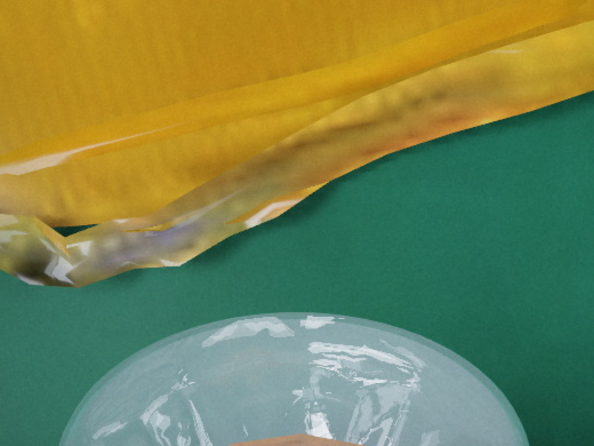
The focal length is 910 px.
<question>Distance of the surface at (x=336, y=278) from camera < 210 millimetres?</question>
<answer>yep</answer>
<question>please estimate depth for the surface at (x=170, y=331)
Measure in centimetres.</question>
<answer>~15.4 centimetres</answer>
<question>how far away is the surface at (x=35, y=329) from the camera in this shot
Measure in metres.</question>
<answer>~0.155 metres</answer>
